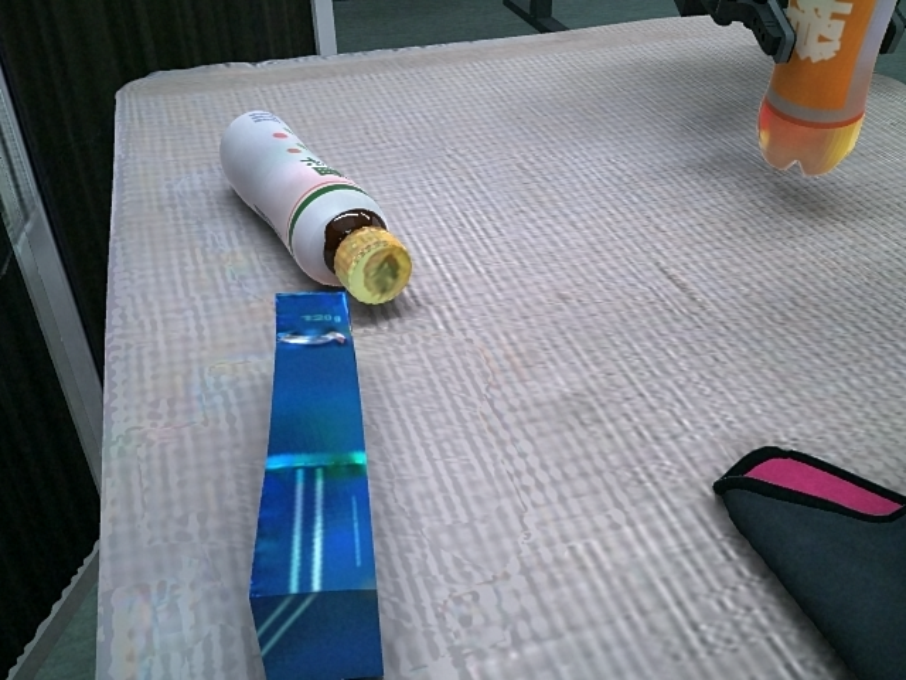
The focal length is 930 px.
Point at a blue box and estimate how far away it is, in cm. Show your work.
Location: (324, 428)
Edges: (261, 490), (367, 482)
Apparent span = √((367 - 261)² + (490 - 482)²) = 106 px
Physical span ≈ 4.0 cm
Depth = focal length · physical span / apparent span = 930 · 4.0 / 106 = 35.1 cm
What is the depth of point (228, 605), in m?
0.373
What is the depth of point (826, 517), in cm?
37.4
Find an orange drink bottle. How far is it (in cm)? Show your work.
Location: (810, 121)
Edges: (774, 67), (867, 93)
Apparent span = √((867 - 774)² + (93 - 67)²) = 97 px
Physical span ≈ 6.0 cm
Depth = focal length · physical span / apparent span = 930 · 6.0 / 97 = 57.5 cm
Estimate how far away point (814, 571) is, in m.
0.354
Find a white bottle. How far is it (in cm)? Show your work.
Location: (275, 177)
Edges: (268, 223), (326, 165)
Apparent span = √((326 - 268)² + (223 - 165)²) = 82 px
Physical span ≈ 5.4 cm
Depth = focal length · physical span / apparent span = 930 · 5.4 / 82 = 61.2 cm
